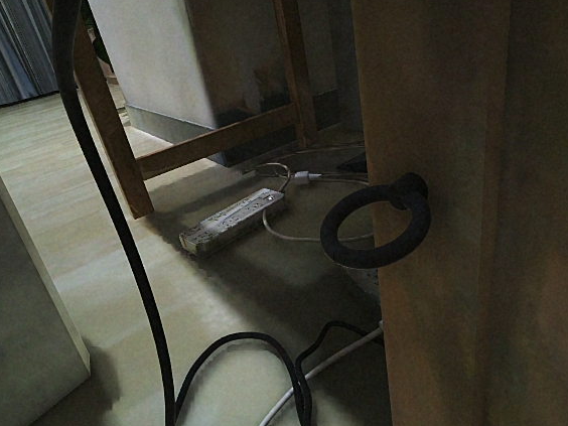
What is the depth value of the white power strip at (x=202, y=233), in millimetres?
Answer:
Around 700 millimeters
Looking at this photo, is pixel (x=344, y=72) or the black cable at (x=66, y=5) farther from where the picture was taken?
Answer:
Pixel (x=344, y=72)
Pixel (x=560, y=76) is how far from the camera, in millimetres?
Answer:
Around 107 millimeters
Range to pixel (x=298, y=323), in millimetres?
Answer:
Around 500 millimeters
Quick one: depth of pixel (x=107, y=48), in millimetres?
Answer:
Around 1604 millimeters
